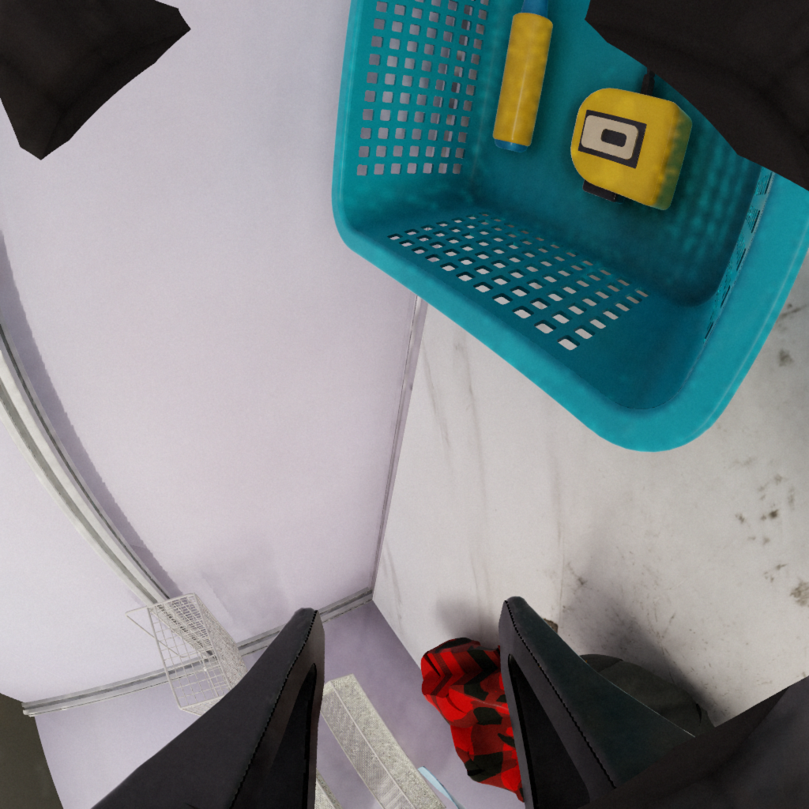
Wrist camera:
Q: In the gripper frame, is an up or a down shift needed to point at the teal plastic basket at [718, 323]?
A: up
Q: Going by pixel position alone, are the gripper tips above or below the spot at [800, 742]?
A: above
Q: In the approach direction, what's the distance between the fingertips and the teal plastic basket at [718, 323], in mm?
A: 21 mm
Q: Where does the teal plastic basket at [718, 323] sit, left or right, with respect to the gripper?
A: right
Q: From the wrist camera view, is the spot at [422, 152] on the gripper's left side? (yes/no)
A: no
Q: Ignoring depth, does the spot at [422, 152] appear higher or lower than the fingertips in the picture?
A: higher
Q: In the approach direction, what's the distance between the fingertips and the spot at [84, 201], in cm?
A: 16 cm
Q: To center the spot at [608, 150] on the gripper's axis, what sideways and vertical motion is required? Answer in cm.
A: right by 10 cm, up by 14 cm
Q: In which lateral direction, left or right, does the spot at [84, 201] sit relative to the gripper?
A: left
